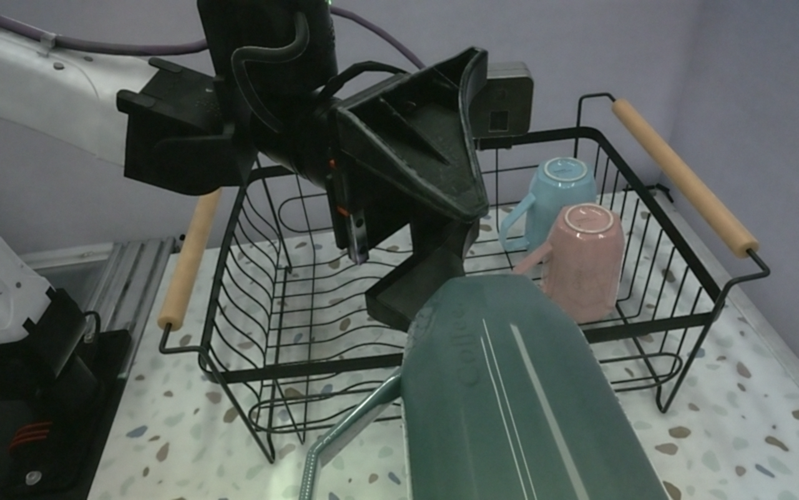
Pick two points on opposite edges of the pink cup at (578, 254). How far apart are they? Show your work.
Real size ≈ 9.2 cm
Opposite edges: (549, 232), (618, 284)
Size in pixels = √((618 - 549)² + (284 - 232)²) = 86 px
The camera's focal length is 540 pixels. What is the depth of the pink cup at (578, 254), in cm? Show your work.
Distance = focal length × real size / size in pixels = 540 × 9.2 / 86 = 57.8 cm
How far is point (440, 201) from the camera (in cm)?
22.1
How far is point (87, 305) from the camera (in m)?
0.72
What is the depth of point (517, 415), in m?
0.16
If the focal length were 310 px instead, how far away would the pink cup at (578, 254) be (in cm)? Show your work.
Distance = focal length × real size / size in pixels = 310 × 9.2 / 86 = 33.2 cm
